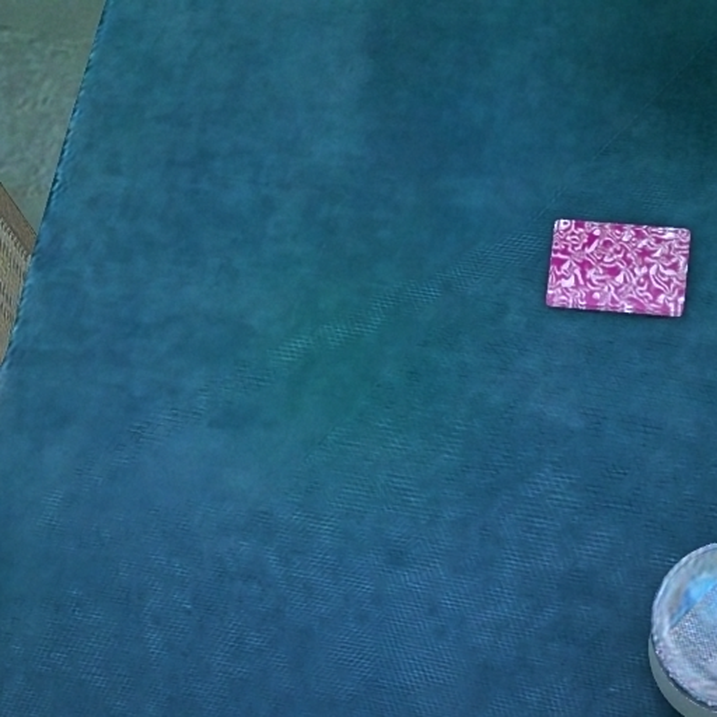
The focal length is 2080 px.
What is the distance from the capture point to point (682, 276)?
4.341 feet

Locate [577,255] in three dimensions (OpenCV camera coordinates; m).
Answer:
(0.141, -0.066, 1.337)

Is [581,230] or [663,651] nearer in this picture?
[663,651]

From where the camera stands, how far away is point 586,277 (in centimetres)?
133.1

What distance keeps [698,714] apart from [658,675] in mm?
32

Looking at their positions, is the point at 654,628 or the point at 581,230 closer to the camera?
the point at 654,628

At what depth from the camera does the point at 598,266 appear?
1333mm

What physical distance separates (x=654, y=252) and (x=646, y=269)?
0.013 meters

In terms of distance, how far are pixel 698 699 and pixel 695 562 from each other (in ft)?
0.263

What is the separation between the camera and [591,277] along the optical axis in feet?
4.367

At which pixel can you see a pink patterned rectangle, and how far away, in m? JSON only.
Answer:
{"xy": [658, 280], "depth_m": 1.324}

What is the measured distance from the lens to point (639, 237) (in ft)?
4.382

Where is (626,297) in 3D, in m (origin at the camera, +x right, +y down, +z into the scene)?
(0.171, -0.039, 1.323)

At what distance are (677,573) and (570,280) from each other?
0.223 m

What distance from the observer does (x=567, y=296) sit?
1329mm

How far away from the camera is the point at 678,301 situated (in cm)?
131.8

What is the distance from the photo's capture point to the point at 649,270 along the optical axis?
1.327 meters
